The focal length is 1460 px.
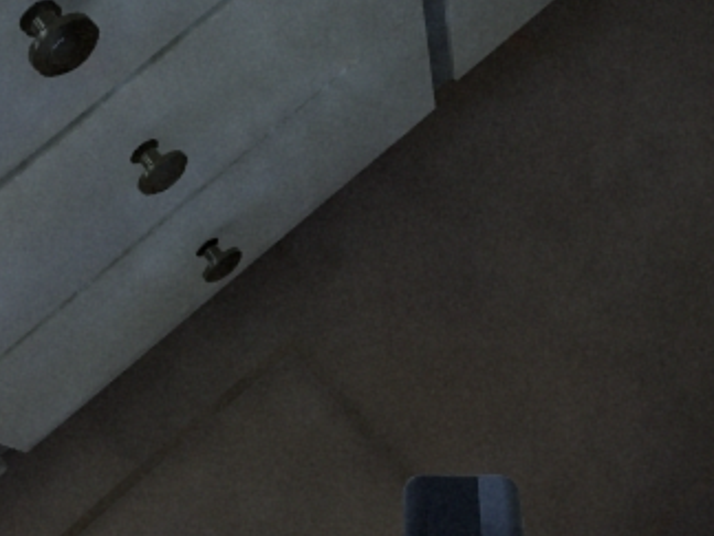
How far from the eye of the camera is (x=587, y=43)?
125.0 cm

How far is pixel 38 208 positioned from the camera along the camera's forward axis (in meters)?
0.800

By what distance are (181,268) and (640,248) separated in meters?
0.398

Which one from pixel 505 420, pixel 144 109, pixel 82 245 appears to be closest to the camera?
pixel 144 109

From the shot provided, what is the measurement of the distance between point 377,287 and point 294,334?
3.14 inches

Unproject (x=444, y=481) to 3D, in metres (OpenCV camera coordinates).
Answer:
(0.008, 0.020, 0.137)

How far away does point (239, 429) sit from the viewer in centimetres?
120.1

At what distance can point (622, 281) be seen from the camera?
1199 mm

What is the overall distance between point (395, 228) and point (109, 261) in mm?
354

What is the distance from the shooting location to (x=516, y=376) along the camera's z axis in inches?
46.82

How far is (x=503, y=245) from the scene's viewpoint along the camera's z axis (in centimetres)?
121.6

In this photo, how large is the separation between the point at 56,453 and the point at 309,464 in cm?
21.1

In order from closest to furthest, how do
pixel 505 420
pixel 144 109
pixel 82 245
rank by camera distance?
pixel 144 109 → pixel 82 245 → pixel 505 420

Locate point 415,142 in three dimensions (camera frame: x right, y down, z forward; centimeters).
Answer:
(5.0, -10.7, 124.4)

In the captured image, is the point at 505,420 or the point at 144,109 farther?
the point at 505,420

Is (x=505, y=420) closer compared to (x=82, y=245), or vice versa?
(x=82, y=245)

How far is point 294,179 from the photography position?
1053 millimetres

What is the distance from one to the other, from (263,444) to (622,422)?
0.961 feet

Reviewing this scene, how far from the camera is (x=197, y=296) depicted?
3.638 feet

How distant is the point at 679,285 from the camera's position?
1.194m

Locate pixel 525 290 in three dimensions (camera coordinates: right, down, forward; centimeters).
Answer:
(14.0, 1.8, 120.5)

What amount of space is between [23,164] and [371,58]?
0.293 metres
